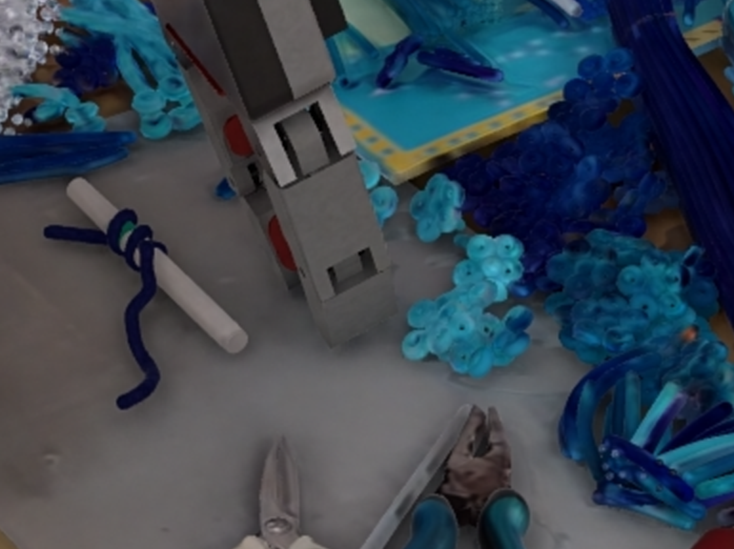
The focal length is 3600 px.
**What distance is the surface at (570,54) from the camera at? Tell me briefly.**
1.80m, roughly.

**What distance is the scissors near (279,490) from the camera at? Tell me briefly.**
1.53m, roughly.

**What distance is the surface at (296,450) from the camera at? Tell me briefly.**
1.56m, roughly.

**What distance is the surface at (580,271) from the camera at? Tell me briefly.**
1.63m, roughly.

